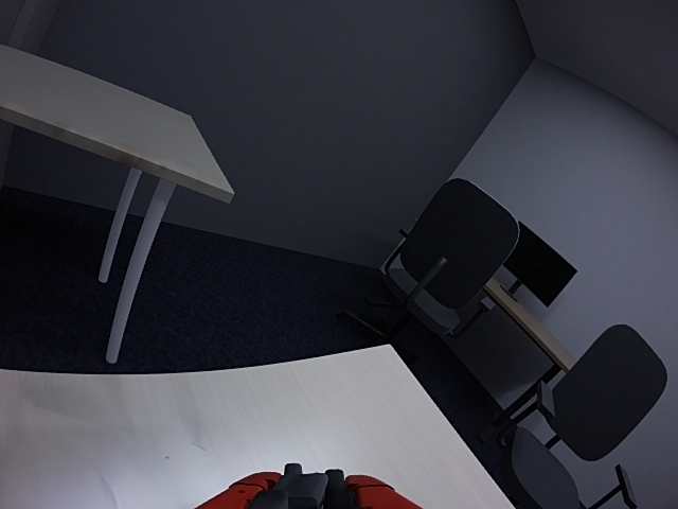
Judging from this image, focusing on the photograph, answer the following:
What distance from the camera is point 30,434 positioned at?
0.415ft

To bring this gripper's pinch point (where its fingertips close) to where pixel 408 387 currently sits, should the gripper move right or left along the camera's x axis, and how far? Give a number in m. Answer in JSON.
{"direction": "right", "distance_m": 0.098}

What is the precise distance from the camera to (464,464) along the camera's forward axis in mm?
371

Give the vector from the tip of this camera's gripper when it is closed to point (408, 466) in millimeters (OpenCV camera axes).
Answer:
(73, 185, 249)

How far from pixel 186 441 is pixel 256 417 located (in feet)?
0.25

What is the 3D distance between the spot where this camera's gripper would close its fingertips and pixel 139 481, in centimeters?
19.3

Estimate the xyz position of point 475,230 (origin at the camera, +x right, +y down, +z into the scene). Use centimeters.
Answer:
(62.2, -10.9, 142.3)

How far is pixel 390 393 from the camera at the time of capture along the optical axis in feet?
1.40

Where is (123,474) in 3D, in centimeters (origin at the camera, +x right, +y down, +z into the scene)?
(-14.6, 14.9, 15.5)

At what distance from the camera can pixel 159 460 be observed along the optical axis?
0.18m

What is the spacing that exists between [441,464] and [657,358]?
1.36 m

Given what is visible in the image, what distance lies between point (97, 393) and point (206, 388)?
10.0 cm

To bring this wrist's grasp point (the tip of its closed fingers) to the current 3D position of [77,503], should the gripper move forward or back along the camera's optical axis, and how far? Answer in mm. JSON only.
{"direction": "forward", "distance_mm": 44}

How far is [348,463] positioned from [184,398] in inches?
6.66

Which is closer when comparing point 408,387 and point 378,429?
point 378,429

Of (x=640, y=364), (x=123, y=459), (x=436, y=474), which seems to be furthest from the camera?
(x=640, y=364)

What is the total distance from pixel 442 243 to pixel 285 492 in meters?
1.56

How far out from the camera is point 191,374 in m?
0.27

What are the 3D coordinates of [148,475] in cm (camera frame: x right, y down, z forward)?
(-13.2, 15.4, 16.8)

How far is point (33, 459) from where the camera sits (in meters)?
0.12

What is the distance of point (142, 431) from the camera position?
193 mm

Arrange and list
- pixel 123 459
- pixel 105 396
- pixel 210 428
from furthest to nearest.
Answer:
1. pixel 210 428
2. pixel 105 396
3. pixel 123 459

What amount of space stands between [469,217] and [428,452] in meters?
1.25

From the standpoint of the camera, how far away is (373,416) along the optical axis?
368mm

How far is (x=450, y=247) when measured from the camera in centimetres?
150.6

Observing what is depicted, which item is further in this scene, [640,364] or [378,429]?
[640,364]
